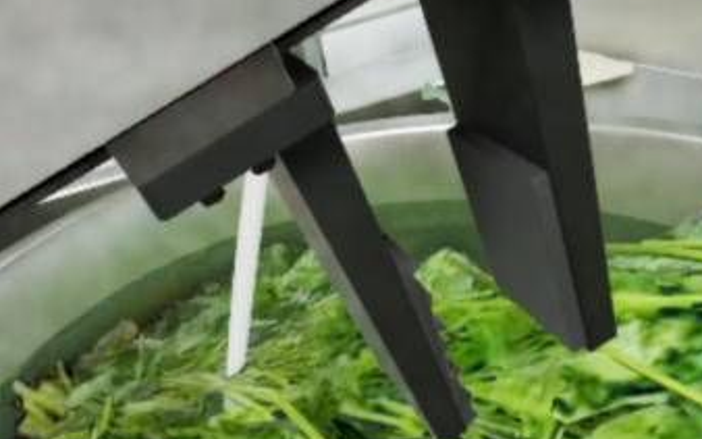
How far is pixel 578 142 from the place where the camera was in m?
0.116

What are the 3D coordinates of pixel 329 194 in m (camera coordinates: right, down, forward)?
(-0.004, -0.003, 0.100)

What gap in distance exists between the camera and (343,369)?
26.6 cm

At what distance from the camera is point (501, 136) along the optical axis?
0.125 metres

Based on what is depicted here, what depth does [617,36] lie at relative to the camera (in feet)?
1.717

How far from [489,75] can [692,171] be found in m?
0.290

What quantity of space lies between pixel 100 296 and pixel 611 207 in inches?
11.51

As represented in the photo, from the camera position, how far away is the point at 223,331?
1.240ft

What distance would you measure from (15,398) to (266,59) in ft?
0.972

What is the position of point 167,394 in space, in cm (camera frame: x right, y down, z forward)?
(-9.1, 8.6, 32.1)

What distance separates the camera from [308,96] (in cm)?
8.7

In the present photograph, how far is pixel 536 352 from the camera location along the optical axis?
0.249 metres

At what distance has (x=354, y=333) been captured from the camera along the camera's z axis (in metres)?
0.291

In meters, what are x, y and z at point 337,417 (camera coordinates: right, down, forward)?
(-0.006, 0.074, 0.250)

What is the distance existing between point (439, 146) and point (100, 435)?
267 mm

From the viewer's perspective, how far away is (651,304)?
223mm
